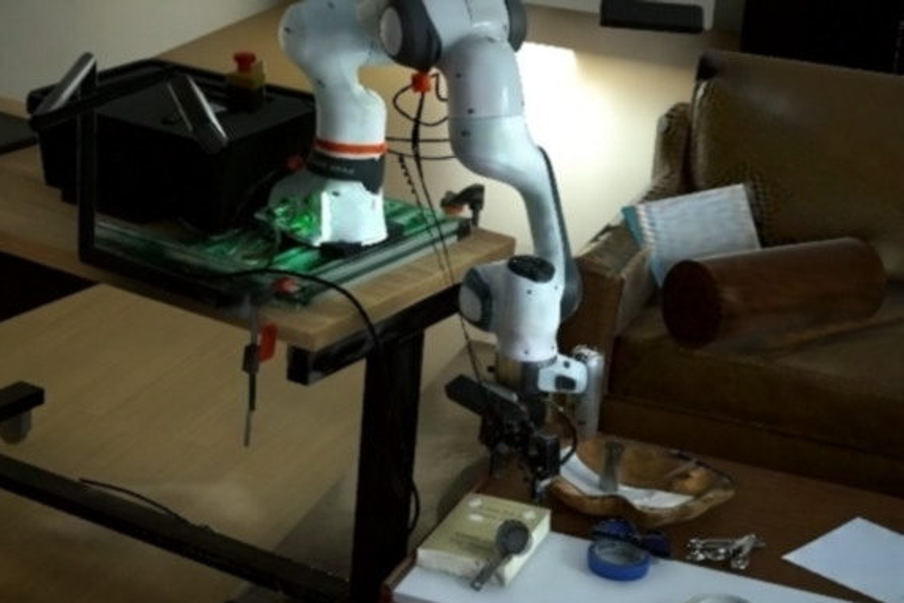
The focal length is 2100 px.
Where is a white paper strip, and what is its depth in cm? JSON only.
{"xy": [649, 494], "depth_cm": 336.9}
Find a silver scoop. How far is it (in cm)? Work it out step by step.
Location: (510, 531)
Opposite edges: (476, 575), (526, 525)
Size in the image = sqrt((526 - 476)**2 + (575 - 525)**2) = 71 px
Physical size ~ 10.7 cm
Depth = focal length * physical size / size in the image = 2100 * 10.7 / 71 = 316.5 cm
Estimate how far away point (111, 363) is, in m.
4.85
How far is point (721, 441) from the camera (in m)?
4.05
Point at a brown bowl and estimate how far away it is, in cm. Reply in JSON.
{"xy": [663, 475], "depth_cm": 340.4}
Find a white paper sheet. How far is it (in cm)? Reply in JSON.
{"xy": [862, 565], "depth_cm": 320.8}
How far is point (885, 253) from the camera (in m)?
4.35
